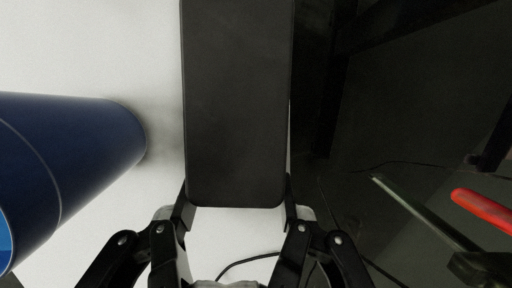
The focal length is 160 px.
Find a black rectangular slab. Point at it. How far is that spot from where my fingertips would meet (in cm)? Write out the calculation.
Where the fingertips would meet: at (239, 173), depth ≈ 14.0 cm
Black rectangular slab: at (223, 139), depth ≈ 10.4 cm
Ahead = object depth − fingertip depth = 10.4 − 14.0 = -3.6 cm
Right of the fingertips ≈ -0.6 cm
Down from the fingertips ≈ -2.8 cm
Total distance = √(ahead² + right² + down²) = √((-3.6)² + (-0.6)² + (-2.8)²) = 4.6 cm
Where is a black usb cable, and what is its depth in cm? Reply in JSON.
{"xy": [278, 253], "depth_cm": 16.3}
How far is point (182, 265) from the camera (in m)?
0.09
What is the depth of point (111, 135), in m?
0.09
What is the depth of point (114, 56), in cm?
11.3
